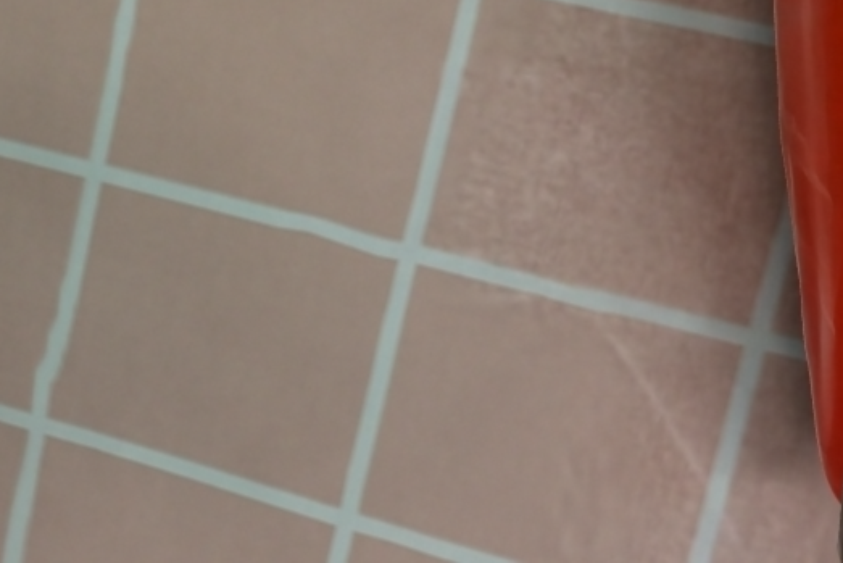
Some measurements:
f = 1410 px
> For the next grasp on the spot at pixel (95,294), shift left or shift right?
Left
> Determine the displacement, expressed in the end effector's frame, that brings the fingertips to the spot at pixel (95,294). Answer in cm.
Left by 3.5cm; down by 4.2cm; forward by 10.1cm
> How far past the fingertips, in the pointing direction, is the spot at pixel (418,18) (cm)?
Approximately 10.3cm
